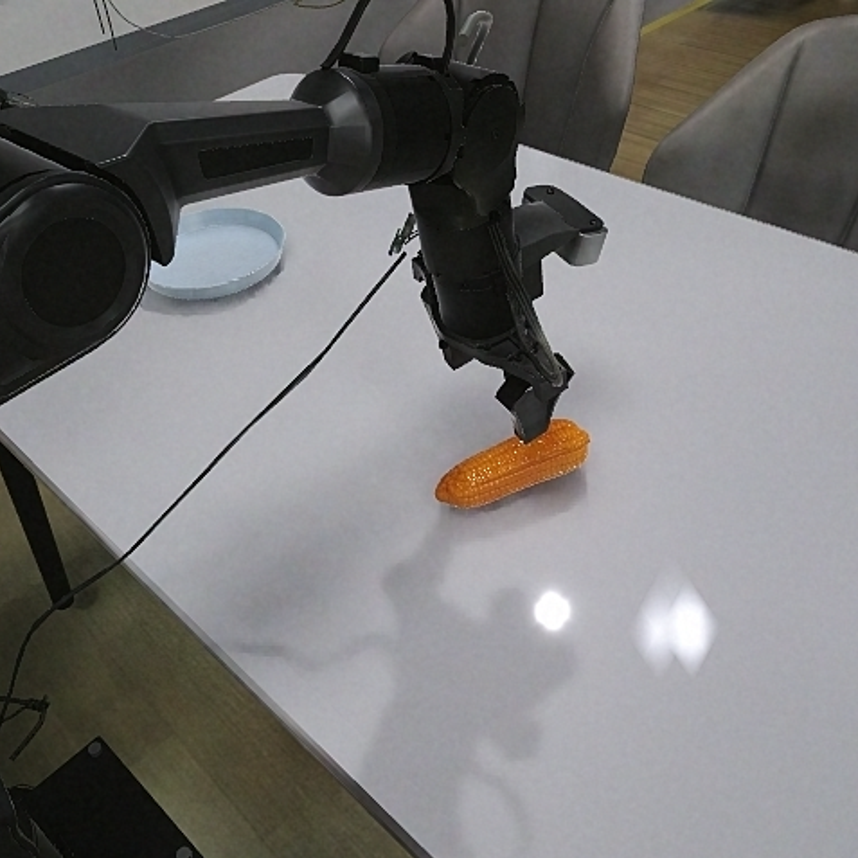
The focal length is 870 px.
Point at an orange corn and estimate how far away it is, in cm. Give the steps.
Location: (549, 457)
Edges: (438, 499), (587, 433)
Size in the image = sqrt((587 - 438)^2 + (499 - 433)^2) = 163 px
Real size ≈ 13.1 cm
Distance from the camera = focal length * real size / size in the image = 870 * 13.1 / 163 = 69.9 cm
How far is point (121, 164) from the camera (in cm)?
28.8
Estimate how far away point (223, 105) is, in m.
0.359
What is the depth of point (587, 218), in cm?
55.4
